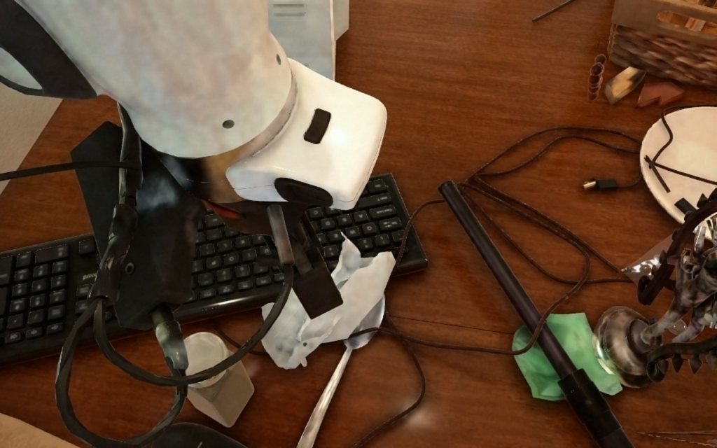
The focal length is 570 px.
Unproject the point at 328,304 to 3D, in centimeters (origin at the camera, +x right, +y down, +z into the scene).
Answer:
(-2.1, 5.7, 40.6)

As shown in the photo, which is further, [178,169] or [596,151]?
[596,151]

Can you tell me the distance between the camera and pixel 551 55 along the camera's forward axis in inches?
32.54

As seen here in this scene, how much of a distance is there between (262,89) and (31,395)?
443 millimetres

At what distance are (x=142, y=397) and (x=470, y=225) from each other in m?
0.36

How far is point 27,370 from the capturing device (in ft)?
1.84

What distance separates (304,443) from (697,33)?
0.68m

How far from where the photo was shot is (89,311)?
0.873 feet

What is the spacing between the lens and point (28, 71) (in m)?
0.25

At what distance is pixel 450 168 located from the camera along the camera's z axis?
706 millimetres

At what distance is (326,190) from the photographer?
29.4 centimetres

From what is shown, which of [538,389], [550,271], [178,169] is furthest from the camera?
[550,271]

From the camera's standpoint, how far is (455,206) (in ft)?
2.00

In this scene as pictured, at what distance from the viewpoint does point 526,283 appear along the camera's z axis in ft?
2.02

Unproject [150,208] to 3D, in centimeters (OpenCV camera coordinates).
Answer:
(-11.9, -0.9, 32.6)

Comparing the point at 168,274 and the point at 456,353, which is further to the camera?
the point at 456,353

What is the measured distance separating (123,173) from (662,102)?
70.5 centimetres
